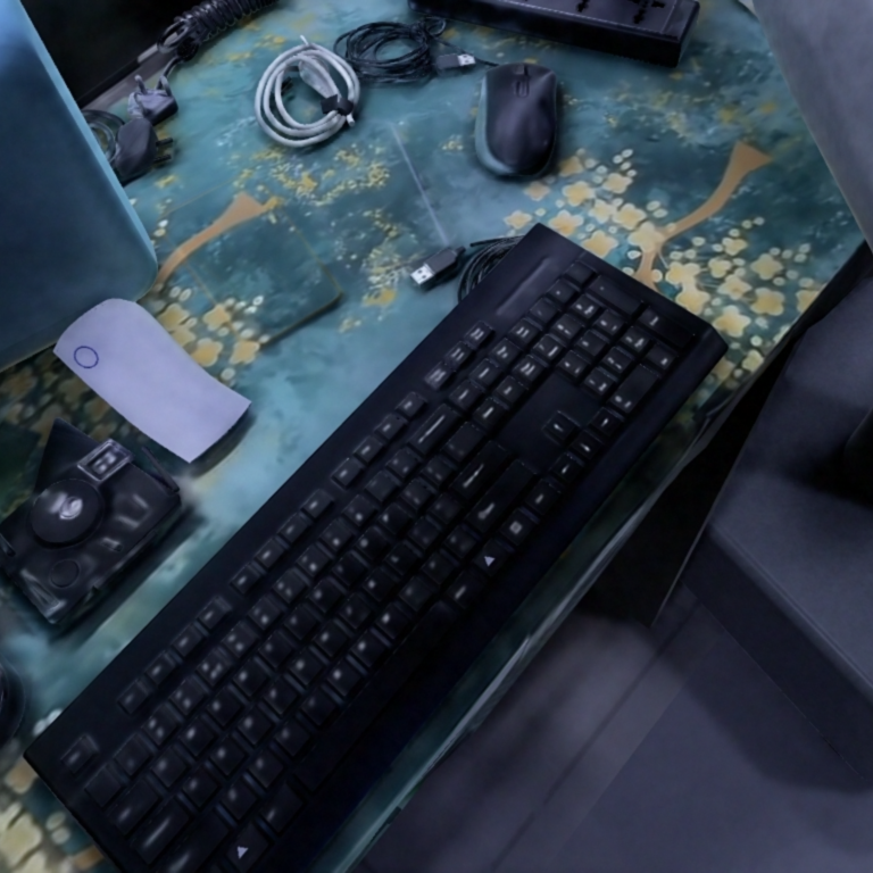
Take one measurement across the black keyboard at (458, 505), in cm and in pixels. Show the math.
True span ≈ 43.6 cm
Endpoints: (111, 865), (663, 295)
Span in the image = √((663 - 111)² + (865 - 295)²) = 793 px
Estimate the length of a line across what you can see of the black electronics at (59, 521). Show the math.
True span ≈ 9.9 cm
Endpoints: (6, 572), (132, 452)
Span in the image = √((132 - 6)² + (572 - 452)²) = 174 px
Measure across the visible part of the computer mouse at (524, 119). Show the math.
True span ≈ 5.7 cm
Endpoints: (476, 119), (555, 119)
Span in the image = 555 - 476 = 79 px
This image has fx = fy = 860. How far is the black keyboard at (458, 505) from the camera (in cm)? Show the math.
Depth = focal length × true span / span in the image = 860 × 43.6 / 793 = 47.3 cm
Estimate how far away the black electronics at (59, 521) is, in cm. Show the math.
Depth = focal length × true span / span in the image = 860 × 9.9 / 174 = 48.9 cm
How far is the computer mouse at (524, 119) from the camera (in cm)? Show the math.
Depth = focal length × true span / span in the image = 860 × 5.7 / 79 = 62.1 cm
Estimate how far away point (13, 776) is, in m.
0.462
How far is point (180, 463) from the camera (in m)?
0.544
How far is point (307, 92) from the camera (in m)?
0.693
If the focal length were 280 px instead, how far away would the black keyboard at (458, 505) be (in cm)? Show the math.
Depth = focal length × true span / span in the image = 280 × 43.6 / 793 = 15.4 cm
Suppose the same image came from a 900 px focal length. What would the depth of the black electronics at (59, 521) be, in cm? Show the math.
Depth = focal length × true span / span in the image = 900 × 9.9 / 174 = 51.2 cm
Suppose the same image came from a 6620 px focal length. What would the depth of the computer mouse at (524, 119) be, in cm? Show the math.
Depth = focal length × true span / span in the image = 6620 × 5.7 / 79 = 477.6 cm
